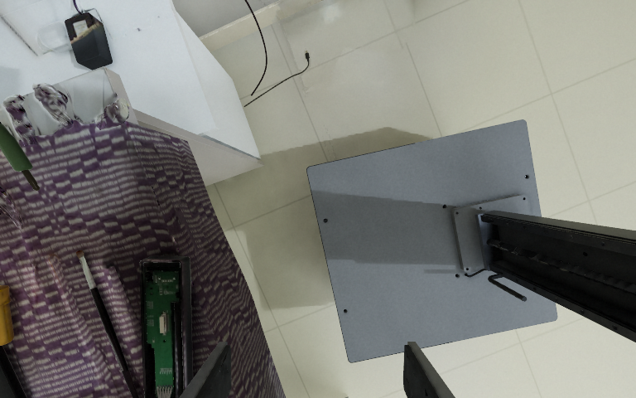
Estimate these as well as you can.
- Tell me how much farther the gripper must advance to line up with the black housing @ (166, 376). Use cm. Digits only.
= 8.5
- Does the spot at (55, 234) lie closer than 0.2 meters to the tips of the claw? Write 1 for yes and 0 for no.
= 0
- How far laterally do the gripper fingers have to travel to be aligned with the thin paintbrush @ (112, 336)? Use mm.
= left: 189
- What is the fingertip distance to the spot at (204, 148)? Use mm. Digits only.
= 447
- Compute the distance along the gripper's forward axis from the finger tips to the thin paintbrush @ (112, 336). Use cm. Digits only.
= 9.3
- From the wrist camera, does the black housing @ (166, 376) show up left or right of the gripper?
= left
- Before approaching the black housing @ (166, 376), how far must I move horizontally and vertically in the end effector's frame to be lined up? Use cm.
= left: 13.5 and down: 7.7
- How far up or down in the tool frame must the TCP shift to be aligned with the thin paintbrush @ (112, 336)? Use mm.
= down: 46
